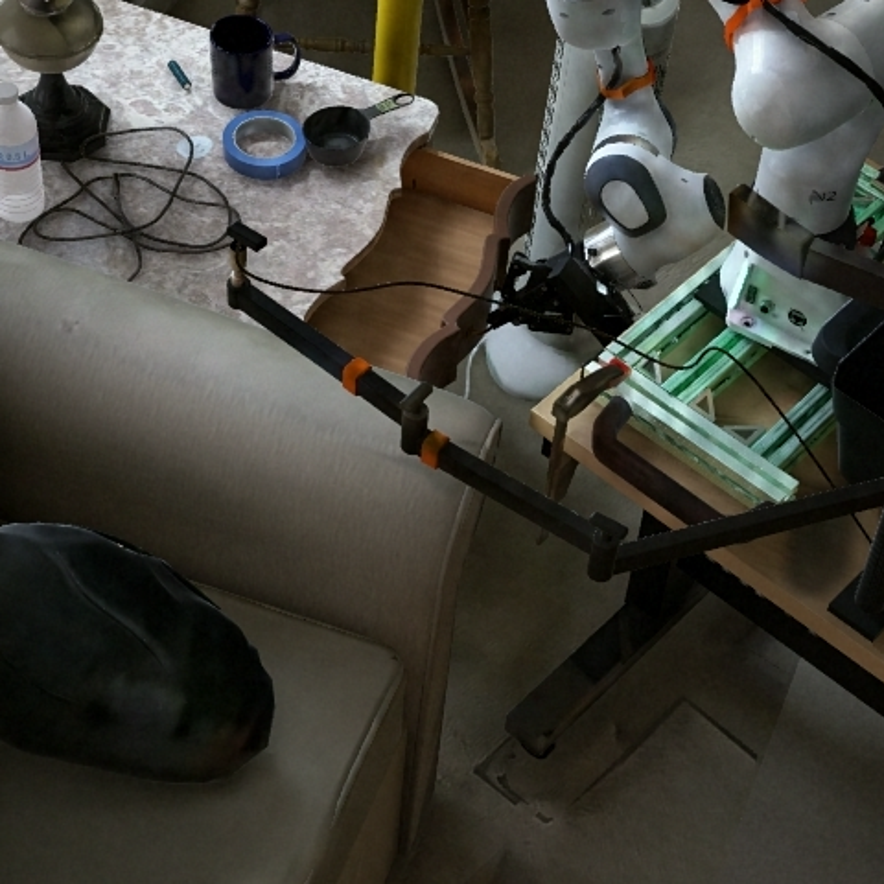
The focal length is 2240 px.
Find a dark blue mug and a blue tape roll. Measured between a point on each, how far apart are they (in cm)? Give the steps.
Dark blue mug: at (238, 59), depth ≈ 291.6 cm
Blue tape roll: at (266, 124), depth ≈ 295.2 cm
Offset across the image ≈ 8.5 cm
Depth offset = 295.2 − 291.6 = 3.6 cm
Total distance = √(offset across the image² + depth offset²) = √(8.5² + 3.6²) = 9.2 cm
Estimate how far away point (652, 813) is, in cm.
300.1
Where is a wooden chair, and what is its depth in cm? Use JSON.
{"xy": [481, 120], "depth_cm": 365.9}
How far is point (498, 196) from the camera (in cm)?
302.9
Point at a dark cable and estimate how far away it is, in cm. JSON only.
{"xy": [122, 220], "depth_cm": 281.5}
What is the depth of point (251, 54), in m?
2.915
